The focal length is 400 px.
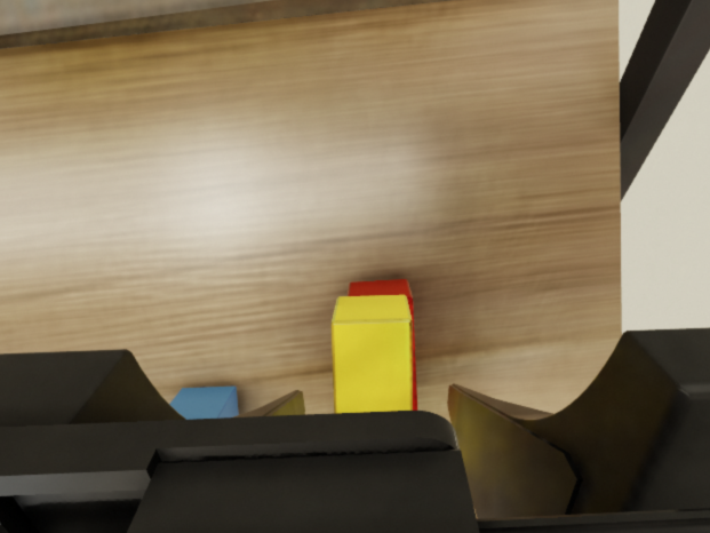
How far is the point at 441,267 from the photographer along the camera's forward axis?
20.7 cm

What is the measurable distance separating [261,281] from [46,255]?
10.8 cm

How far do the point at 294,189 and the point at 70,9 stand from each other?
0.13 meters

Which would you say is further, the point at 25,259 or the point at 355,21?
the point at 25,259

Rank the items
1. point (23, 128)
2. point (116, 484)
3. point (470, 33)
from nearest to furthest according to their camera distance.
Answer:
point (116, 484)
point (470, 33)
point (23, 128)

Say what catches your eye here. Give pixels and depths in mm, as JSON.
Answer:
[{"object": "yellow block", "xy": [375, 353], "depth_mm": 157}]

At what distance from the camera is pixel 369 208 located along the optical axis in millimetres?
201

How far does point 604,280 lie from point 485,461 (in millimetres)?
138

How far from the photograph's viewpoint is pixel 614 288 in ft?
0.68

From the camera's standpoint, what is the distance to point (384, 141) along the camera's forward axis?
0.19 m

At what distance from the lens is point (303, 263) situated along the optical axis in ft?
0.69

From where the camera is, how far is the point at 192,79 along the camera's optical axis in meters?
0.19

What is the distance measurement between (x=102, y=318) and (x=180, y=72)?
132 millimetres

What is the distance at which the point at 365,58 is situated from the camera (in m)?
0.18

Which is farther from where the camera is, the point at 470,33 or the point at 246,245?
the point at 246,245

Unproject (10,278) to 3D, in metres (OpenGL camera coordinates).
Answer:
(-0.174, -0.003, -0.218)

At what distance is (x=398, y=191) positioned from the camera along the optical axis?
0.648ft

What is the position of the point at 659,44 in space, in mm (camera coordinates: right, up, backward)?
(128, 94, -151)
